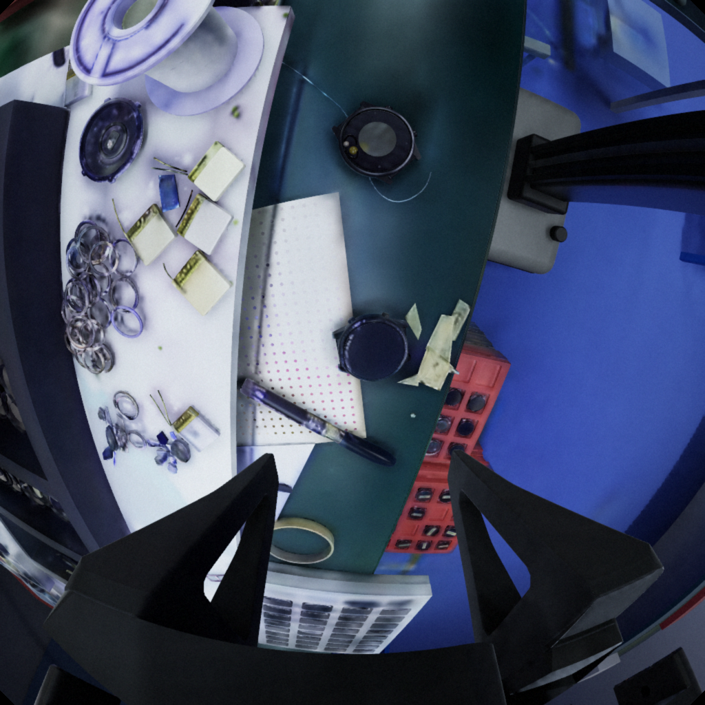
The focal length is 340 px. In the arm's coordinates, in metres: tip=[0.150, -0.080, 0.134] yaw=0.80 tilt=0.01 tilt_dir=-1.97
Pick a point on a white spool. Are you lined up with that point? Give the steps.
White spool: pixel (212, 60)
Where the gripper would land: (361, 339)
Error right in the picture ≈ -0.058 m
Error up in the picture ≈ 0.156 m
Picture right, in the arm's axes = (cos(yaw), sin(yaw)) = (cos(0.80), sin(0.80)) = (0.697, 0.717)
Picture up, in the arm's axes = (-sin(yaw), cos(yaw)) = (-0.717, 0.697)
Move = error right × picture right + error up × picture up = -0.058 × (0.697, 0.717) + 0.156 × (-0.717, 0.697) = (-0.152, 0.067) m
Target = tip + move = (0.150, -0.080) + (-0.152, 0.067) = (-0.002, -0.013) m
Length of the move = √((-0.152)² + 0.067²) = 0.166 m
Lined up (within 0.02 m)? 0.166 ≥ 0.02, so no
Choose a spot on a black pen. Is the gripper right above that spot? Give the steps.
Black pen: pixel (343, 436)
Where the gripper would land: (361, 339)
Error right in the picture ≈ -0.015 m
Error up in the picture ≈ -0.085 m
Picture right, in the arm's axes = (cos(yaw), sin(yaw)) = (cos(0.80), sin(0.80)) = (0.697, 0.717)
Picture up, in the arm's axes = (-sin(yaw), cos(yaw)) = (-0.717, 0.697)
Move = error right × picture right + error up × picture up = -0.015 × (0.697, 0.717) + (-0.085) × (-0.717, 0.697) = (0.050, -0.070) m
Target = tip + move = (0.150, -0.080) + (0.050, -0.070) = (0.200, -0.150) m
Length of the move = √(0.050² + (-0.070)²) = 0.086 m
Lined up (within 0.02 m)? 0.086 ≥ 0.02, so no
